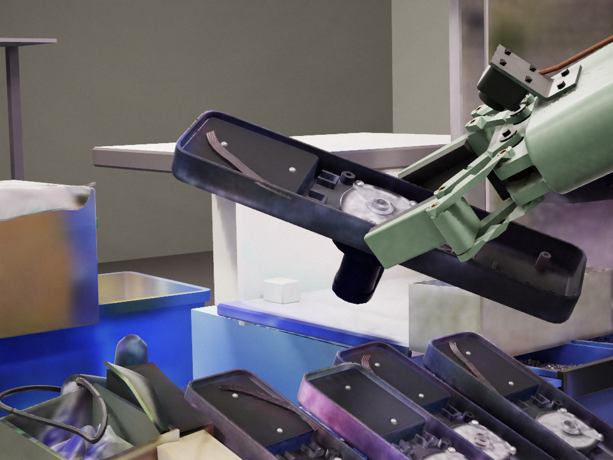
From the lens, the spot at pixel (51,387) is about 867 mm away.
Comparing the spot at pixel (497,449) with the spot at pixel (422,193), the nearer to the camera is the spot at pixel (422,193).
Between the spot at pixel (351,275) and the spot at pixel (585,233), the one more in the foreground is the spot at pixel (351,275).
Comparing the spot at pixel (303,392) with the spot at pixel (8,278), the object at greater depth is the spot at pixel (8,278).
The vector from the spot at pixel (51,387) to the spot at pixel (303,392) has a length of 187 mm.
